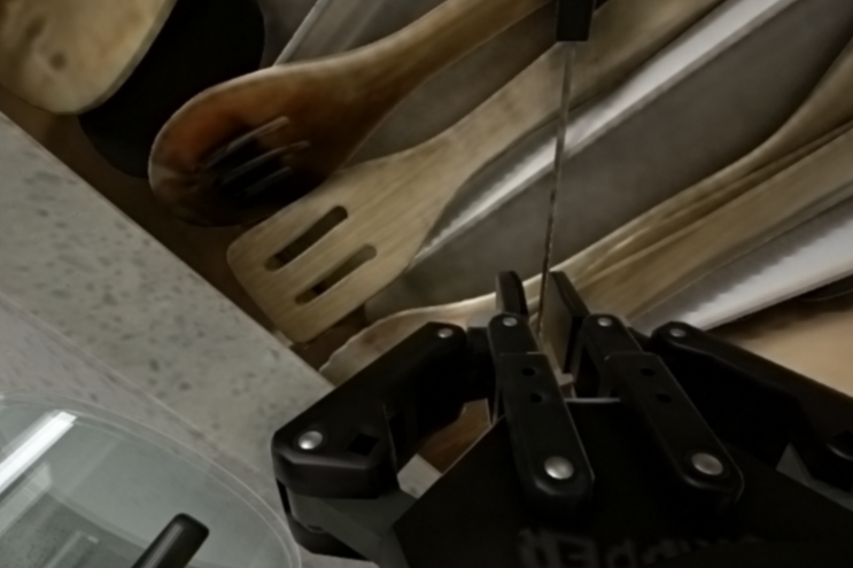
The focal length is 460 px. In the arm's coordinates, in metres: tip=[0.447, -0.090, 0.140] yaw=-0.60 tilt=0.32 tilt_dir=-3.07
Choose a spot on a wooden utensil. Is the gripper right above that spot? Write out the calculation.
Wooden utensil: at (620, 36)
Spot straight below the gripper: (544, 212)
Offset right in the image ≈ 0.017 m
Offset up in the image ≈ 0.080 m
Image right, in the arm's axes = (cos(yaw), sin(yaw)) = (cos(-0.60), sin(-0.60)) = (0.825, -0.565)
Image up, in the arm's axes = (-sin(yaw), cos(yaw)) = (0.565, 0.825)
Move = offset right × image right + offset up × image up = 0.017 × (0.825, -0.565) + 0.080 × (0.565, 0.825) = (0.059, 0.056) m
New position = tip + move = (0.447, -0.090) + (0.059, 0.056) = (0.506, -0.034) m
Distance to move = √(0.059² + 0.056²) = 0.081 m
Lined up (within 0.02 m)? 0.081 ≥ 0.02, so no
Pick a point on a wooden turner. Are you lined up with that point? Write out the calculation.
Wooden turner: at (623, 287)
Spot straight below the gripper: (544, 212)
Offset right in the image ≈ 0.039 m
Offset up in the image ≈ -0.010 m
Image right, in the arm's axes = (cos(yaw), sin(yaw)) = (cos(-0.60), sin(-0.60)) = (0.825, -0.565)
Image up, in the arm's axes = (-sin(yaw), cos(yaw)) = (0.565, 0.825)
Move = offset right × image right + offset up × image up = 0.039 × (0.825, -0.565) + (-0.010) × (0.565, 0.825) = (0.027, -0.030) m
New position = tip + move = (0.447, -0.090) + (0.027, -0.030) = (0.474, -0.120) m
Distance to move = √(0.027² + (-0.030)²) = 0.040 m
Lined up (within 0.02 m)? 0.040 ≥ 0.02, so no
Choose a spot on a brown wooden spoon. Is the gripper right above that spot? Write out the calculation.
Brown wooden spoon: at (401, 63)
Spot straight below the gripper: (544, 212)
Offset right in the image ≈ -0.057 m
Offset up in the image ≈ 0.070 m
Image right, in the arm's axes = (cos(yaw), sin(yaw)) = (cos(-0.60), sin(-0.60)) = (0.825, -0.565)
Image up, in the arm's axes = (-sin(yaw), cos(yaw)) = (0.565, 0.825)
Move = offset right × image right + offset up × image up = -0.057 × (0.825, -0.565) + 0.070 × (0.565, 0.825) = (-0.007, 0.090) m
New position = tip + move = (0.447, -0.090) + (-0.007, 0.090) = (0.440, 0.000) m
Distance to move = √((-0.007)² + 0.090²) = 0.090 m
Lined up (within 0.02 m)? 0.090 ≥ 0.02, so no
